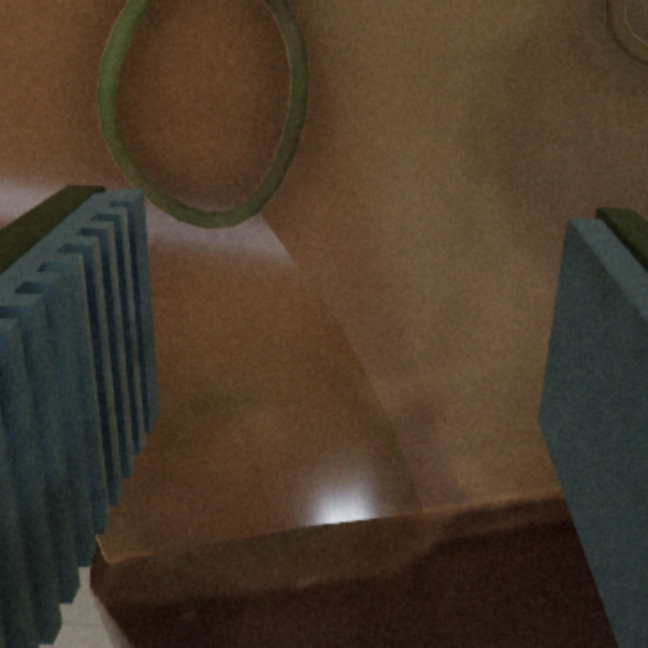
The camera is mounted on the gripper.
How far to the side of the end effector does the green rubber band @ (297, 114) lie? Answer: 0.008 m to the left
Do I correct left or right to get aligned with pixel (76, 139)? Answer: Left
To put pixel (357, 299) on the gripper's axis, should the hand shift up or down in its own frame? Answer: Down
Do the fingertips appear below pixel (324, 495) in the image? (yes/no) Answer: No
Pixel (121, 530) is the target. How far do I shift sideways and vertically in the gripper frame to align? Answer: 0.045 m to the left / 0.067 m down
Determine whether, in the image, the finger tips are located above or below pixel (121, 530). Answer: Above
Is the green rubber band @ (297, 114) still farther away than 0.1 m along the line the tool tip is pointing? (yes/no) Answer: No
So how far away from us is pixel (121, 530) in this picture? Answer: 0.157 m
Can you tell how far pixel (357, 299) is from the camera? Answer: 0.138 m
